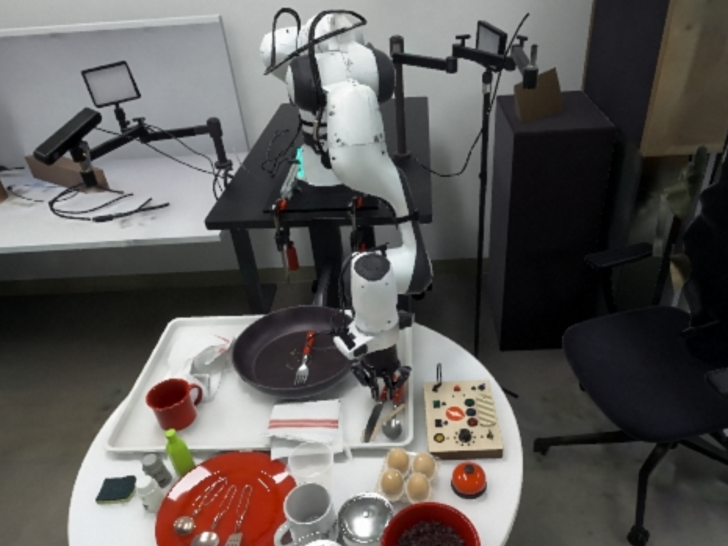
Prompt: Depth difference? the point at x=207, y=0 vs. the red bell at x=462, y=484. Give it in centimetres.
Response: 131

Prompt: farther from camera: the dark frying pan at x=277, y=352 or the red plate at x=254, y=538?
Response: dark frying pan

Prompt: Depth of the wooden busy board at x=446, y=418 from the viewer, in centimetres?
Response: 115

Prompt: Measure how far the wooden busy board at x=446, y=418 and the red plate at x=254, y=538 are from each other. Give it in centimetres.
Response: 44

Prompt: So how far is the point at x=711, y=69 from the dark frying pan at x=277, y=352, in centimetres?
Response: 147

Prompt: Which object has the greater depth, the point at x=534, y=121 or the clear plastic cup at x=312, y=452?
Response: point at x=534, y=121

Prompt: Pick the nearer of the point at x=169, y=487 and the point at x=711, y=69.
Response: point at x=169, y=487

